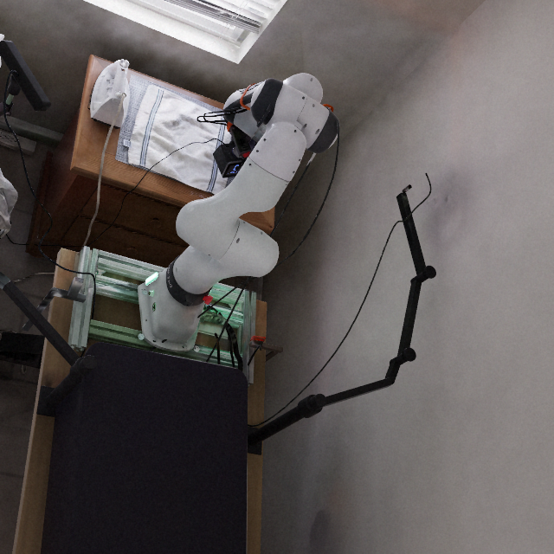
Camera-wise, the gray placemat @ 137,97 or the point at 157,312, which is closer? The point at 157,312 is closer to the camera.
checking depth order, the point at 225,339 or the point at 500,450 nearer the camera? The point at 500,450 is the nearer one.
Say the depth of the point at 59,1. Roughly 2.68 meters.
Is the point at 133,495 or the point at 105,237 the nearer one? The point at 133,495.
